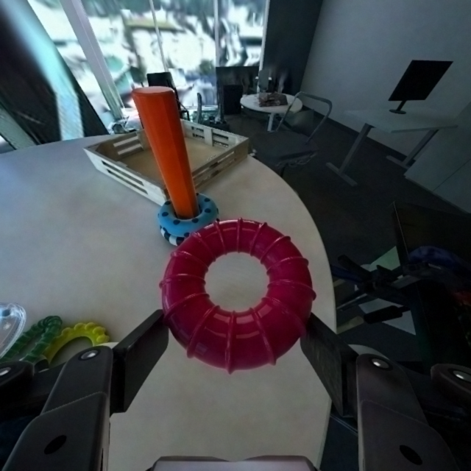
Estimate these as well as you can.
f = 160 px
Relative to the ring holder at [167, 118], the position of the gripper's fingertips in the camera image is lower.
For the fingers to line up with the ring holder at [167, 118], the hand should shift 7 cm left.
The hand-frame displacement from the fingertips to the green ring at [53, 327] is 19 cm left, 4 cm down and 7 cm forward.
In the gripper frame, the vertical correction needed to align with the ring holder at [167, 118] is 17 cm up.
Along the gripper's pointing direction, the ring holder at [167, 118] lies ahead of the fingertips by 4 cm.
